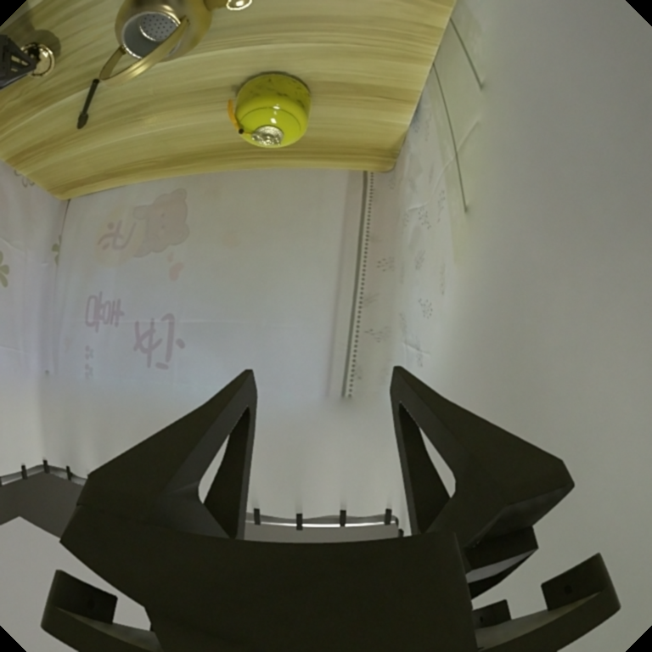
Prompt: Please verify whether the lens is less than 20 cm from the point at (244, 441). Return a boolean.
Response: true

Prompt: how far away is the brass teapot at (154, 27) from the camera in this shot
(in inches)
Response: 8.1 in

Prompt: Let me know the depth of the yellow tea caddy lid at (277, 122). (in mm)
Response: 393 mm

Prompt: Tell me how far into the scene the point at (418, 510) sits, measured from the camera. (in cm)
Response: 8.5 cm

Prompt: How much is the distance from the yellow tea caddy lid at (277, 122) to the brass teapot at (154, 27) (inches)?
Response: 9.6 in

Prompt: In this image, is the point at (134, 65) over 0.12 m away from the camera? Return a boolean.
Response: true

